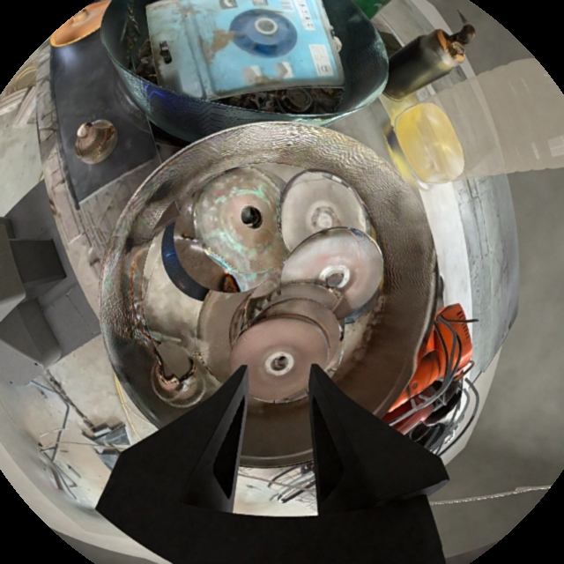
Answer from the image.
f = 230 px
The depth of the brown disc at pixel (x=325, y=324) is 22.8cm.
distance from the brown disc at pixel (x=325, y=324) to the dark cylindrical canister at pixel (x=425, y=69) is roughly 33.0cm
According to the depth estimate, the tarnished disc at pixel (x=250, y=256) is 20.5cm from the camera.
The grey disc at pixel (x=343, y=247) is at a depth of 19.5cm.
